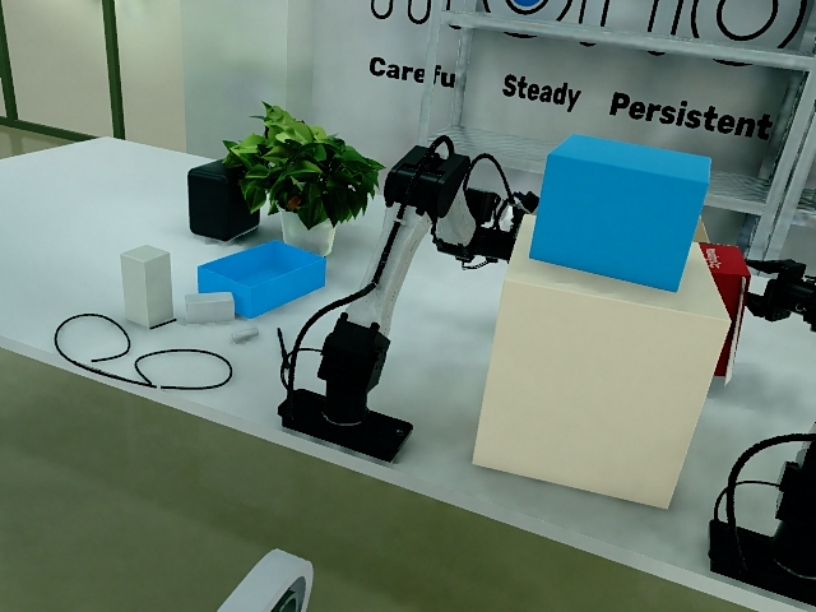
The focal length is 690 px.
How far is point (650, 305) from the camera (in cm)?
85.4
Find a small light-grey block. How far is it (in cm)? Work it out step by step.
Position in the image: (222, 307)
Opposite edges: (184, 309), (234, 306)
Size in the image = sqrt((234 - 184)^2 + (309 - 306)^2) = 50 px
Real size ≈ 9.1 cm
Distance from the camera = focal length * real size / size in the image = 690 * 9.1 / 50 = 125.6 cm
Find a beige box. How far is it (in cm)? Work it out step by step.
Position in the image: (597, 412)
Opposite edges: (495, 332), (709, 382)
Size in the image = sqrt((709 - 495)^2 + (382 - 332)^2) = 220 px
Real size ≈ 27.8 cm
Distance from the camera = focal length * real size / size in the image = 690 * 27.8 / 220 = 87.2 cm
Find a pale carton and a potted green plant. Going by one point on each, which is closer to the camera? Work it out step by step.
Pale carton: at (140, 273), depth ≈ 123.2 cm
Potted green plant: at (316, 199), depth ≈ 157.3 cm
Depths: 123.2 < 157.3
Closer to the camera: pale carton
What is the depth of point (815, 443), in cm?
81.4
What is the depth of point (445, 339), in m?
1.352
